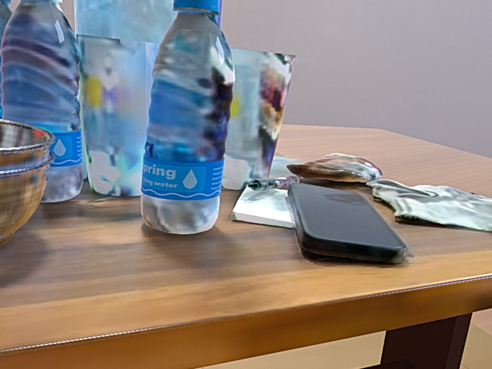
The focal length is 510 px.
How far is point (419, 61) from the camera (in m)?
1.75
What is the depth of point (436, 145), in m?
1.07
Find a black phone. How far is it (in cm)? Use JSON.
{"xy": [344, 214], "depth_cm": 42.7}
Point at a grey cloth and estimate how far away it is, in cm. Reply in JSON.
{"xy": [406, 206], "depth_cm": 51.0}
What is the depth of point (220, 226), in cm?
40.9
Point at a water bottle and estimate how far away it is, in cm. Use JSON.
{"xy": [184, 159], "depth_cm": 35.9}
